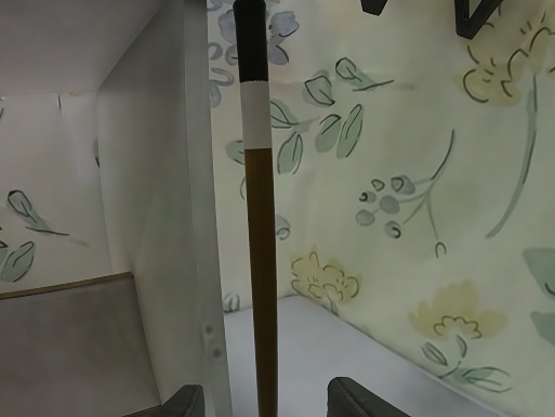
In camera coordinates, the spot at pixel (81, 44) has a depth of 13.7cm.
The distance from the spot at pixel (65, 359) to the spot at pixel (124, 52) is 23.1cm.
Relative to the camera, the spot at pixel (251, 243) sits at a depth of 9.2cm.
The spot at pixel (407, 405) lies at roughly 24.9cm from the camera.
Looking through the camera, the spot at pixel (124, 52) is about 16.6cm away.
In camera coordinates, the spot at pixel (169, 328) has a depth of 16.4cm.
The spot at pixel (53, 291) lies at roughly 18.0cm from the camera.
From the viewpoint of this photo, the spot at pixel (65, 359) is 18.8cm away.
